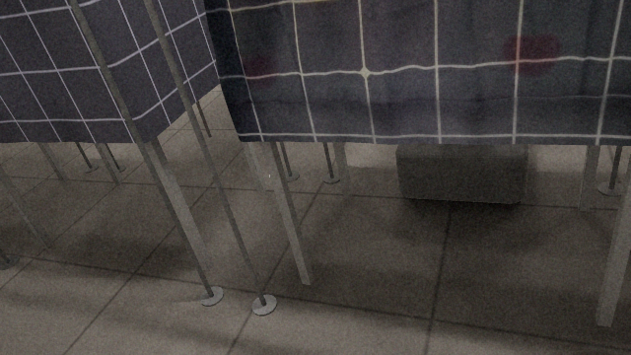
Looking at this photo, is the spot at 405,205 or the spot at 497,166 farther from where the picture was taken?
The spot at 405,205
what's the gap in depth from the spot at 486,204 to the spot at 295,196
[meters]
0.30 m
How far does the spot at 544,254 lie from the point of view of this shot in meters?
1.52 m
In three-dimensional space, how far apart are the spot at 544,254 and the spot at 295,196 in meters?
1.05 m
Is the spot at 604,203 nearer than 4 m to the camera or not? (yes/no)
Yes
